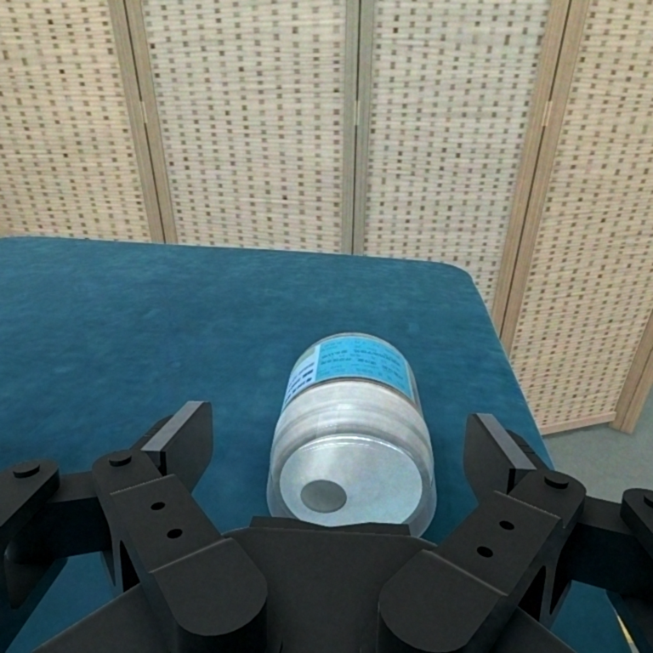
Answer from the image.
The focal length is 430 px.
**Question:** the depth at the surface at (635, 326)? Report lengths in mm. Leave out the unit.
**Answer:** 1173

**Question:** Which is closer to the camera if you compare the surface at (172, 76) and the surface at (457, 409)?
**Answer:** surface at (457, 409)

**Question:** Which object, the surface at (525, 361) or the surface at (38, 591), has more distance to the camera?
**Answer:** surface at (525, 361)

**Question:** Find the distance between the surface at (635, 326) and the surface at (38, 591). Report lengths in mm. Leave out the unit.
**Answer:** 1414

